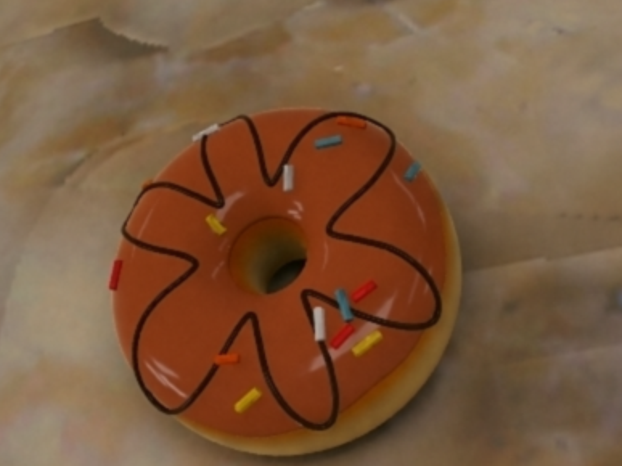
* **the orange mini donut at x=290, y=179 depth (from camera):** 15 centimeters
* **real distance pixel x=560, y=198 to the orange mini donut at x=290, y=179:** 5 centimeters
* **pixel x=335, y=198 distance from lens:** 14 centimeters
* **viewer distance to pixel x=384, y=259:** 14 centimeters
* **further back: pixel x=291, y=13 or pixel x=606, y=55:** pixel x=291, y=13
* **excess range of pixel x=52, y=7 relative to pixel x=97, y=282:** 3 centimeters
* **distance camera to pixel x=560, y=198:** 16 centimeters
